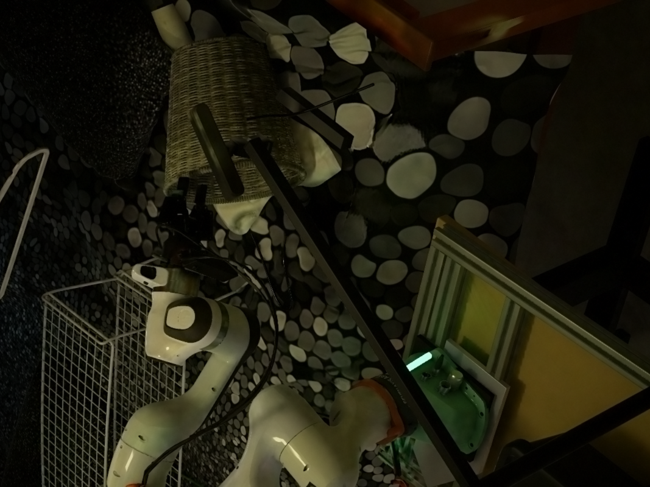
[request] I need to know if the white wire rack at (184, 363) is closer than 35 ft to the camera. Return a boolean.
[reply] True
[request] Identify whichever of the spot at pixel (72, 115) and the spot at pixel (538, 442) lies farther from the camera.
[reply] The spot at pixel (72, 115) is farther.
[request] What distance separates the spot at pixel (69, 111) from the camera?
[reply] The depth is 14.6 ft.
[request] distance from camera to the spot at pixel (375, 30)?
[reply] 12.0 ft.
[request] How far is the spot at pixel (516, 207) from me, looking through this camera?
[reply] I'd estimate 13.2 ft.
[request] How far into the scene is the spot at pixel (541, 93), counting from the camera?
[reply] Estimated at 12.7 ft.
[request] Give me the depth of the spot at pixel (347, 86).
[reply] It's about 12.9 ft away.
